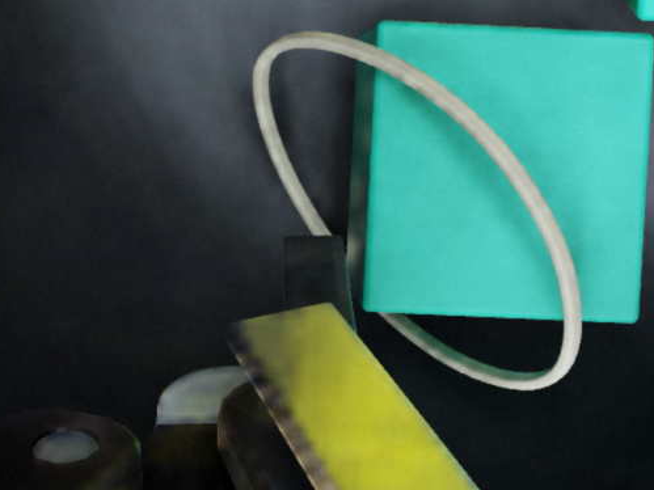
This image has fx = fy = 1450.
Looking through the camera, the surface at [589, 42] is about 16.4 cm away.
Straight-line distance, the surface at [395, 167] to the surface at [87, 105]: 4.4 cm.
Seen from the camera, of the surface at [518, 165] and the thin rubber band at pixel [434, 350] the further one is the thin rubber band at pixel [434, 350].
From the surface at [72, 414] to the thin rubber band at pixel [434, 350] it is 7.4 cm.
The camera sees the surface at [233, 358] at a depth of 18.5 cm.
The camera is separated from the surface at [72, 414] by 12.1 cm.
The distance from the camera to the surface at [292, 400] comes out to 10.9 cm.
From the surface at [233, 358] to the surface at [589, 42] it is 6.0 cm.
